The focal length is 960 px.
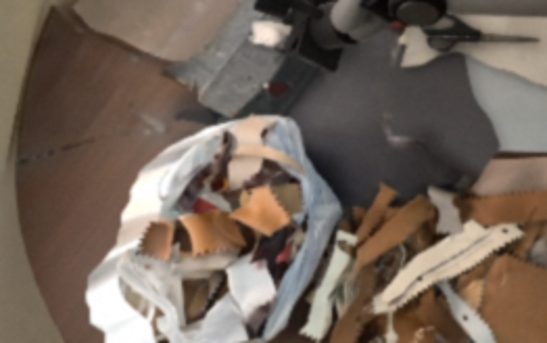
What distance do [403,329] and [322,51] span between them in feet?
1.187

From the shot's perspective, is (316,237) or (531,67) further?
(531,67)

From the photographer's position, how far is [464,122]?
1312 millimetres

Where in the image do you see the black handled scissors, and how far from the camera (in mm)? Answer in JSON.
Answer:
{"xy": [456, 32], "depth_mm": 1327}

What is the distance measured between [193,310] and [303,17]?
1.290 feet

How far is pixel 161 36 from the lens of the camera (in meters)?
1.416

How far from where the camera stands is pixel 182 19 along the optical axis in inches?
55.79

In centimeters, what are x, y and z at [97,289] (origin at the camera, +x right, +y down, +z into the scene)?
(-22.0, 14.7, 118.4)

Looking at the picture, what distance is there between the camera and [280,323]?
3.932 feet

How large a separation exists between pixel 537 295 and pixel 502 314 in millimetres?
50

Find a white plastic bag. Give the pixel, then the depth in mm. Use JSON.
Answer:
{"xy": [107, 295], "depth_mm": 1171}

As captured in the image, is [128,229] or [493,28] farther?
[493,28]

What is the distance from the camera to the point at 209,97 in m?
1.324

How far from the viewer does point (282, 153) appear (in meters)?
1.207

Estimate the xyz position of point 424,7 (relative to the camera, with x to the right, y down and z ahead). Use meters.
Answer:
(0.166, -0.181, 1.090)

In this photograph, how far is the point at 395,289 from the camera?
1215 mm

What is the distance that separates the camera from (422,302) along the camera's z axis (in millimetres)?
1199

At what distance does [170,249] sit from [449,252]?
1.166 ft

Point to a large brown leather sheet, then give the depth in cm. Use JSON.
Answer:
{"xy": [512, 287], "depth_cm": 123.7}
